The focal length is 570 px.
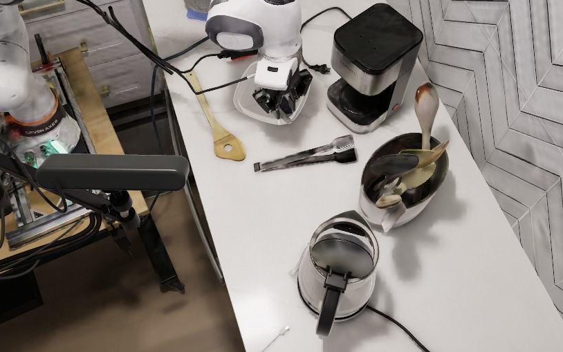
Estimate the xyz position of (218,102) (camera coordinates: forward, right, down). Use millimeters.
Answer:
(1416, -156, -183)

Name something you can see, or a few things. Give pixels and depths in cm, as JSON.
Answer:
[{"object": "black silver coffee maker", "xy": [386, 37], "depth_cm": 117.7}, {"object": "wooden spatula", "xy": [225, 140], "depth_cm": 136.0}, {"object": "glass vessel", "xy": [333, 288], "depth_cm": 98.7}]

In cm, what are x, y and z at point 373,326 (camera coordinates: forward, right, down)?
(117.6, 18.9, 30.9)

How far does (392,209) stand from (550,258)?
0.347 metres

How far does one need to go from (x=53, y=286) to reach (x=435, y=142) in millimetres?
1584

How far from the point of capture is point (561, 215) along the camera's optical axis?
1071 mm

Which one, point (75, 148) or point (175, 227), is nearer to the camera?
point (75, 148)

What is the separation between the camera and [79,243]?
1448mm

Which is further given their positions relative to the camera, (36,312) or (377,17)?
(36,312)

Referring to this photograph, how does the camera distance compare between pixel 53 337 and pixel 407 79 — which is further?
pixel 53 337

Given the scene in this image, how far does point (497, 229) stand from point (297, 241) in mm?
444

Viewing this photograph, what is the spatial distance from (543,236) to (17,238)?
3.981 feet

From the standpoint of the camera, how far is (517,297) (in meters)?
1.200

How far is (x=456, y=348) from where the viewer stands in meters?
1.157

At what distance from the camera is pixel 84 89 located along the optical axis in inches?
65.40

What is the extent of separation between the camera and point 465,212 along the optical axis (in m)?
1.284

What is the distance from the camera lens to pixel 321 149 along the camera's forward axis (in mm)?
1292

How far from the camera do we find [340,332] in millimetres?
1171
